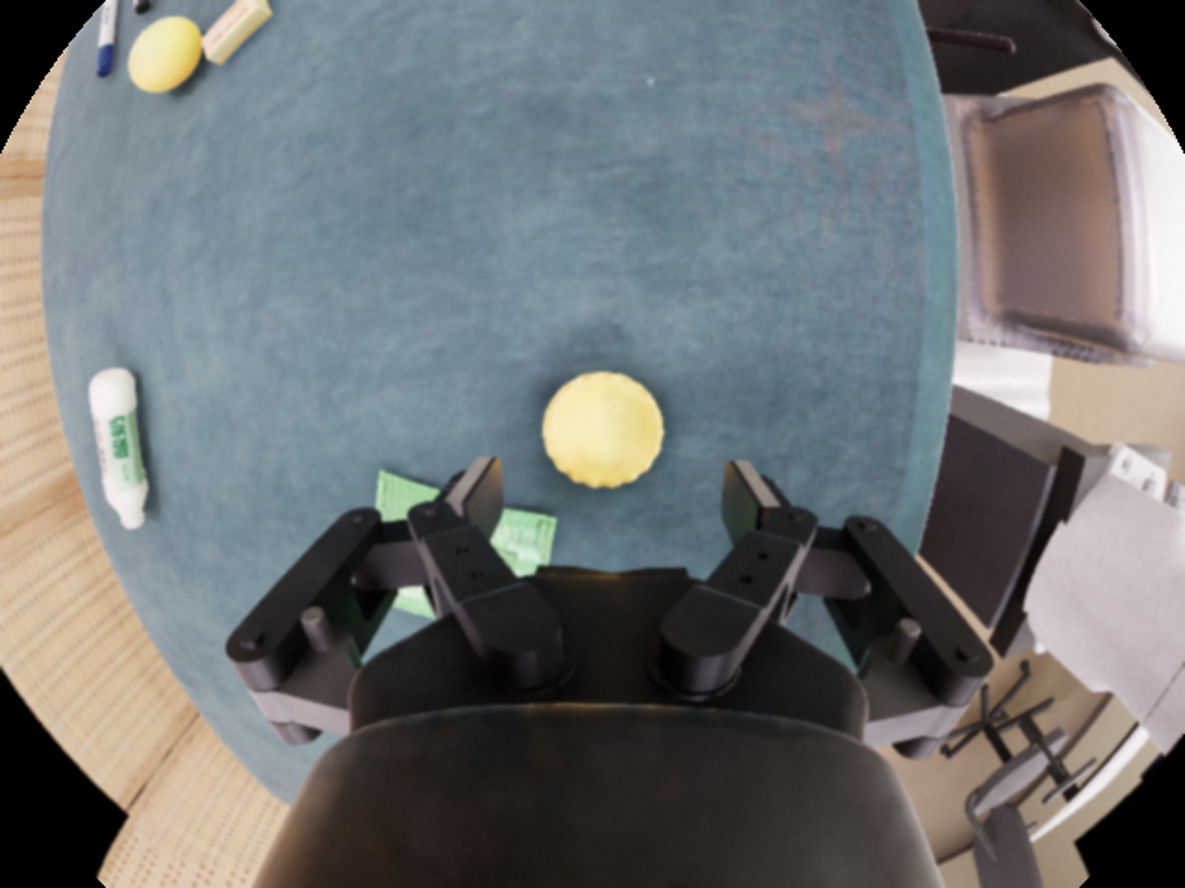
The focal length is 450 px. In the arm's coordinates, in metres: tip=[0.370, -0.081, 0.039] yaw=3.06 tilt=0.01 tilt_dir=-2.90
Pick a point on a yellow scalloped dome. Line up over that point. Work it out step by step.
Yellow scalloped dome: pixel (586, 433)
Spot straight below the gripper: (612, 441)
Gap right in the picture ~ -0.011 m
Gap up in the picture ~ 0.004 m
Picture right, in the arm's axes = (cos(yaw), sin(yaw)) = (cos(3.06), sin(3.06)) = (-0.997, 0.082)
Picture up, in the arm's axes = (-sin(yaw), cos(yaw)) = (-0.082, -0.997)
Move = gap right * picture right + gap up * picture up = -0.011 * (-0.997, 0.082) + 0.004 * (-0.082, -0.997) = (0.011, -0.005) m
Target = tip + move = (0.370, -0.081) + (0.011, -0.005) = (0.381, -0.086) m
Distance to move = sqrt(0.011**2 + (-0.005)**2) = 0.012 m
Lined up already (within 0.02 m)? 0.012 < 0.02, so yes
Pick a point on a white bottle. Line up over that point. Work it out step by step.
White bottle: pixel (121, 446)
Spot straight below the gripper: (612, 441)
Gap right in the picture ~ -0.326 m
Gap up in the picture ~ -0.001 m
Picture right, in the arm's axes = (cos(yaw), sin(yaw)) = (cos(3.06), sin(3.06)) = (-0.997, 0.082)
Picture up, in the arm's axes = (-sin(yaw), cos(yaw)) = (-0.082, -0.997)
Move = gap right * picture right + gap up * picture up = -0.326 * (-0.997, 0.082) + (-0.001) * (-0.082, -0.997) = (0.325, -0.026) m
Target = tip + move = (0.370, -0.081) + (0.325, -0.026) = (0.695, -0.107) m
Distance to move = sqrt(0.325**2 + (-0.026)**2) = 0.326 m
Lined up already (within 0.02 m)? 0.326 >= 0.02, so no
